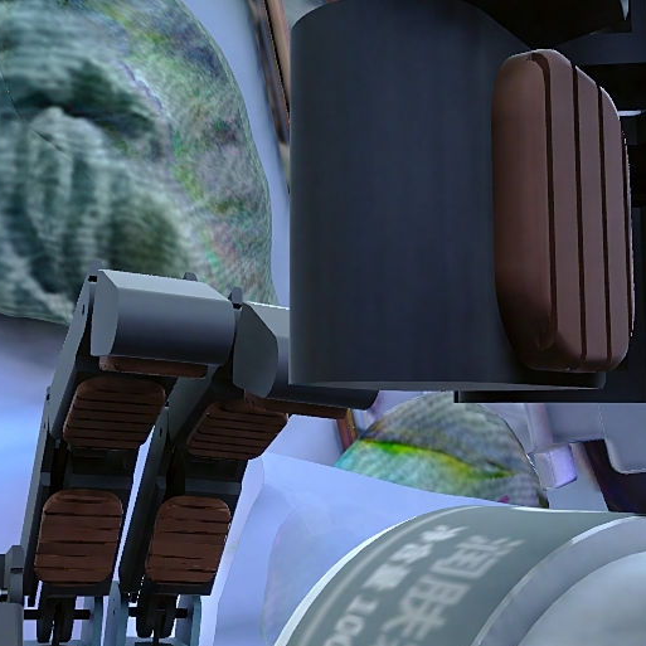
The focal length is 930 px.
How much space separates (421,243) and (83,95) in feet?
1.095

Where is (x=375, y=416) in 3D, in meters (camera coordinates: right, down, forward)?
(0.026, 0.046, 0.456)

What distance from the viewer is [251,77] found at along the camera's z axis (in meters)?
0.445

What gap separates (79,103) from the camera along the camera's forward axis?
1.156 ft

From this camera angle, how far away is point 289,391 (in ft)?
0.514

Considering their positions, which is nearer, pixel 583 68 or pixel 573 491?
pixel 583 68

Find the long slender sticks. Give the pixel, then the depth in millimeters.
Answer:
(258, 19), 443 millimeters

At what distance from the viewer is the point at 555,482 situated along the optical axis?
39.2 centimetres

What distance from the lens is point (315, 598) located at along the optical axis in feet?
0.338

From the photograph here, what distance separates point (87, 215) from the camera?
0.349 metres

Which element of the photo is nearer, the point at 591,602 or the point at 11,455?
the point at 591,602

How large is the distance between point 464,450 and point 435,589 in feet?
1.232

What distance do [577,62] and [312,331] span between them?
0.033 meters

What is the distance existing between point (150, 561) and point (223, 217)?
0.583 feet

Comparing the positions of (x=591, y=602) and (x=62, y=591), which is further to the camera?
(x=62, y=591)

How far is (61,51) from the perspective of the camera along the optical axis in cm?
34.9

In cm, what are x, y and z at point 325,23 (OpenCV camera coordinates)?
(0.0, -1.5, 4.7)

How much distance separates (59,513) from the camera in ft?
0.679
